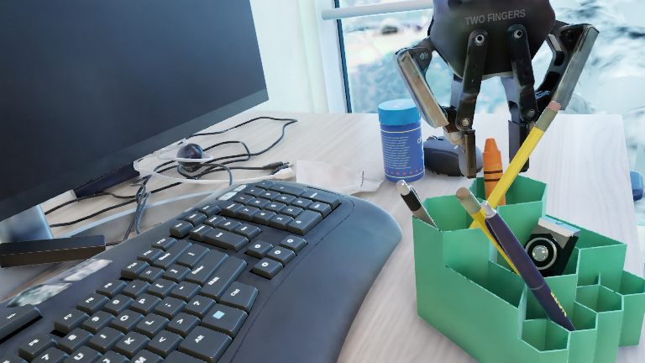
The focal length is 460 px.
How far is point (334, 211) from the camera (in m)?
0.466
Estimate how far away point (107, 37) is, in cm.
46.4
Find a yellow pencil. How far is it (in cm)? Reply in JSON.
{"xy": [542, 124], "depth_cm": 29.1}
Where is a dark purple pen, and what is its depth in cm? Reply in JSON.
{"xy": [506, 241], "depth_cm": 25.0}
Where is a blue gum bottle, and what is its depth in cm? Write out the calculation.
Position in the image: (402, 139)
Edges: (381, 143), (422, 139)
Size in the image = √((422 - 381)² + (143 - 139)²) = 41 px
Real size ≈ 5.0 cm
Distance from the camera = focal length × real size / size in the image = 460 × 5.0 / 41 = 56.1 cm
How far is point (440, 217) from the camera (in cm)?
34.8
